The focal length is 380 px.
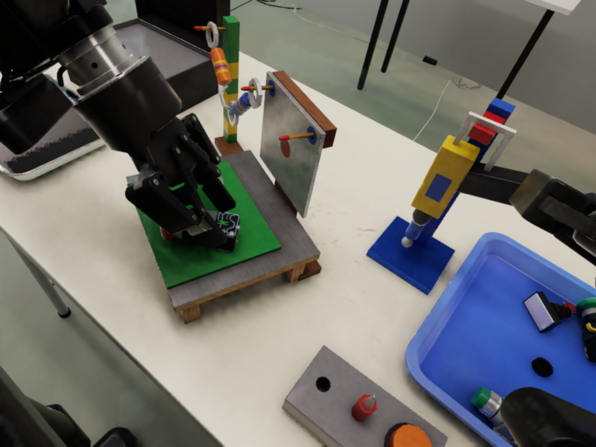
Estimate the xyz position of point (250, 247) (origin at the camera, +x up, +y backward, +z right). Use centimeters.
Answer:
(-2.7, -42.3, -5.3)

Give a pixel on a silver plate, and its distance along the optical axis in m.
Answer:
(293,168), 0.429 m

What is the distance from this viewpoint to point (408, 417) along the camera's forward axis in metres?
0.36

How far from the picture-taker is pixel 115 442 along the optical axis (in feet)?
2.94

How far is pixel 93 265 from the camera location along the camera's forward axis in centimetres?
45.9

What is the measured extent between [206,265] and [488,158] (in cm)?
199.6

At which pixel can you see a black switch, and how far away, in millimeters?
[546, 314], 472 millimeters

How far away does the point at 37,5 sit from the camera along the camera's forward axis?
259 mm

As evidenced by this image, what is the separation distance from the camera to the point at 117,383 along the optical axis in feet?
3.40

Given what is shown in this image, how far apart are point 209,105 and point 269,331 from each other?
46.6cm

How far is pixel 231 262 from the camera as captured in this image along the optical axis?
0.41m

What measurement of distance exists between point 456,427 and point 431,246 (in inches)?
9.19

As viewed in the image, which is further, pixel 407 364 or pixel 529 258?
pixel 529 258

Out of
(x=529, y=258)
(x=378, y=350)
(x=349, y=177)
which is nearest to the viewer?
(x=378, y=350)

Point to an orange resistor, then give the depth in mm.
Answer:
(218, 61), 485 mm

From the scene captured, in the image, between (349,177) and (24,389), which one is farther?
(24,389)

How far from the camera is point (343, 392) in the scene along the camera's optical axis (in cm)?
37.2

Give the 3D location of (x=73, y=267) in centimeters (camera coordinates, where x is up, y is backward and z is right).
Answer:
(-5.3, -45.3, -26.9)

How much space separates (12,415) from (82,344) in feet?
2.96

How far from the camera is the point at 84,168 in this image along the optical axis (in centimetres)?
56.2
